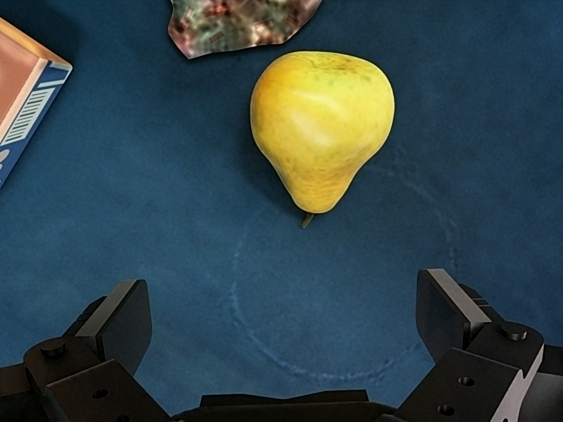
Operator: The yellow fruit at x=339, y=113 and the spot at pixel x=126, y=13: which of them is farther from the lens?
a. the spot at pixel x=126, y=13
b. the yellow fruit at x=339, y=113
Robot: a. the spot at pixel x=126, y=13
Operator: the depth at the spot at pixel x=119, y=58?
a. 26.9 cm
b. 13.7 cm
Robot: a. 26.9 cm
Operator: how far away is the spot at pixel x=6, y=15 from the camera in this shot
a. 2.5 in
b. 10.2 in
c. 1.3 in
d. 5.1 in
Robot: b. 10.2 in
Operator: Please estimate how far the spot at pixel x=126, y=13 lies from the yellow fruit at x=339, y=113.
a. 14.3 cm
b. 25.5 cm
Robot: a. 14.3 cm
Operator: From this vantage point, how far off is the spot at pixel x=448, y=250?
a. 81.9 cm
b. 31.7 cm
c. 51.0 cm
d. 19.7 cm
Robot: b. 31.7 cm
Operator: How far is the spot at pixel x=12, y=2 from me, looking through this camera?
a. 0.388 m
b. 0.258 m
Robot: b. 0.258 m
